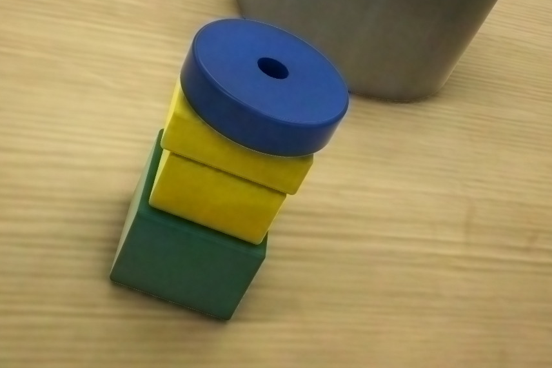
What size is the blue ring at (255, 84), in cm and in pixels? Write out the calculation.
Real span ≈ 3.6 cm
Opposite edges: (188, 50), (338, 126)
Span in pixels = √((338 − 188)² + (126 − 50)²) = 168 px
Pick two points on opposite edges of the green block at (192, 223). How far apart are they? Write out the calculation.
Real span ≈ 3.6 cm
Opposite edges: (130, 202), (266, 249)
Span in pixels = √((266 − 130)² + (249 − 202)²) = 144 px
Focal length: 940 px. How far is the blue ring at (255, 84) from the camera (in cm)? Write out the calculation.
Depth = focal length × real span / span in pixels = 940 × 3.6 / 168 = 20.1 cm
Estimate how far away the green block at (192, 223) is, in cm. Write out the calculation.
Depth = focal length × real span / span in pixels = 940 × 3.6 / 144 = 23.5 cm
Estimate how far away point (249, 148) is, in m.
0.197
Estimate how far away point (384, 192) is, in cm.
29.9
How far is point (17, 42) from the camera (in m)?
0.289
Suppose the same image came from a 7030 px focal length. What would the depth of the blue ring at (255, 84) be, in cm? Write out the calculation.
Depth = focal length × real span / span in pixels = 7030 × 3.6 / 168 = 150.6 cm
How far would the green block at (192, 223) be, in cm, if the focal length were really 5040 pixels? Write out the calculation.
Depth = focal length × real span / span in pixels = 5040 × 3.6 / 144 = 126.0 cm
